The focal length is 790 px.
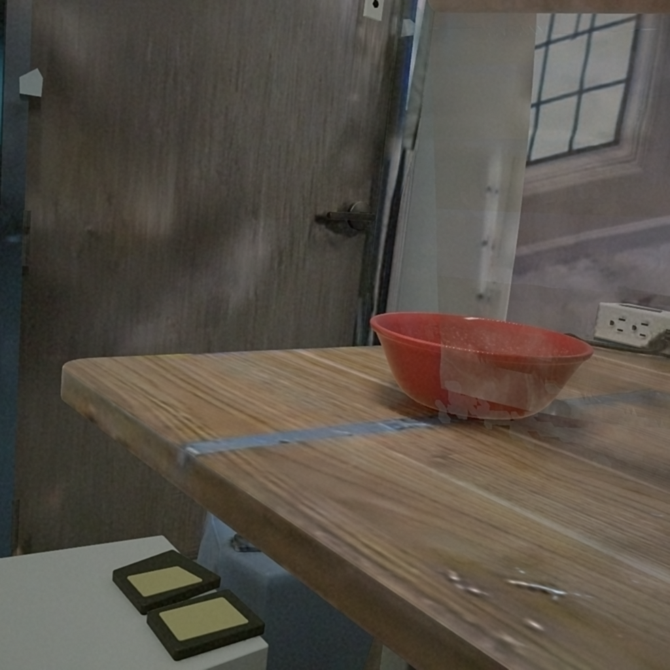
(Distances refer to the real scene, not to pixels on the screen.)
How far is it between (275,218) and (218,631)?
119.3cm

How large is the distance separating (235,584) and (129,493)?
592 mm

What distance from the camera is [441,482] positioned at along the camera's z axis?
1.375 ft

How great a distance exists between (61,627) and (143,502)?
0.841 meters

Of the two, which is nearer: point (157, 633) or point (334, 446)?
point (334, 446)

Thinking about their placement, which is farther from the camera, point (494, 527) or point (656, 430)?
point (656, 430)

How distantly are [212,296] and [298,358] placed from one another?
140.5cm

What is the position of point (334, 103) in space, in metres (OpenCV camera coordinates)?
(-0.003, -0.636, 2.175)

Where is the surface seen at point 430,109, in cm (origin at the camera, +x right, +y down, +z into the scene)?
(27.4, -64.4, 226.7)

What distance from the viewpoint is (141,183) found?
6.153ft

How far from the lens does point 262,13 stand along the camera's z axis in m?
1.982

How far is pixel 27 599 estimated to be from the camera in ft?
4.228

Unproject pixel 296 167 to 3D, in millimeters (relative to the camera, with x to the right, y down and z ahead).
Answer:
(-103, -451, 2142)

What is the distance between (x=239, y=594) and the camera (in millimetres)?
1538

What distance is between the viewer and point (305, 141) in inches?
84.33

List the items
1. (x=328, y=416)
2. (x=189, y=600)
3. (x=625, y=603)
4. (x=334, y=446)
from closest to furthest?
(x=625, y=603) → (x=334, y=446) → (x=328, y=416) → (x=189, y=600)

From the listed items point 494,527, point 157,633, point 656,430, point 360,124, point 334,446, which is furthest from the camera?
point 360,124

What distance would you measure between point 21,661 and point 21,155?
1028 millimetres

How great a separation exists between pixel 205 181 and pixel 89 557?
0.959 meters

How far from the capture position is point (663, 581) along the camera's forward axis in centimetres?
33.0

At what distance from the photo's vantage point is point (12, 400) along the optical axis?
69.62 inches

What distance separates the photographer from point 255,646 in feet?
4.018
